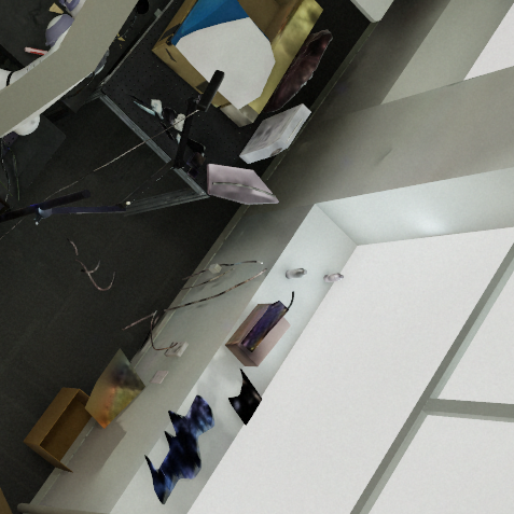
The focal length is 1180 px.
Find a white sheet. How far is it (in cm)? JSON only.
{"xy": [245, 46], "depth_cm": 452.2}
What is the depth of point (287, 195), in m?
5.34
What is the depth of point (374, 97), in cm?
534.7
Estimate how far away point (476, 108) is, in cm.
447.9
